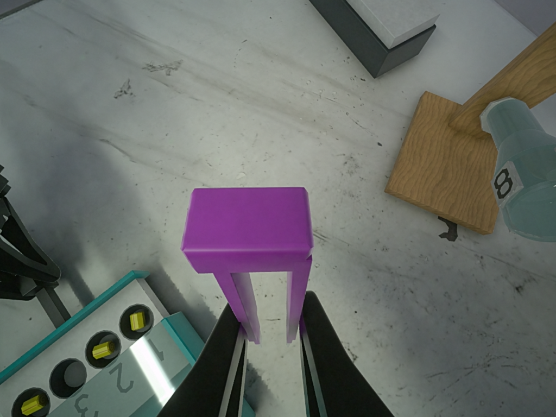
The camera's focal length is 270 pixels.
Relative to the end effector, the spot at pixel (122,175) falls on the left.
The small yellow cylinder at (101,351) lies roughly 0.199m from the fingertips.
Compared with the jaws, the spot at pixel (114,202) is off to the left.
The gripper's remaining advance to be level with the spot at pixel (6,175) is 0.199m.
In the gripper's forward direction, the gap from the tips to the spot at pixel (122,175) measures 0.198m.
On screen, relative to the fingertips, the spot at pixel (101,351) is lower.
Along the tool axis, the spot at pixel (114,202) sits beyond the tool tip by 0.176m.
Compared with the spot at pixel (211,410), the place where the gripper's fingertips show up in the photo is higher.
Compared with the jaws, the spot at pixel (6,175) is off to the left.
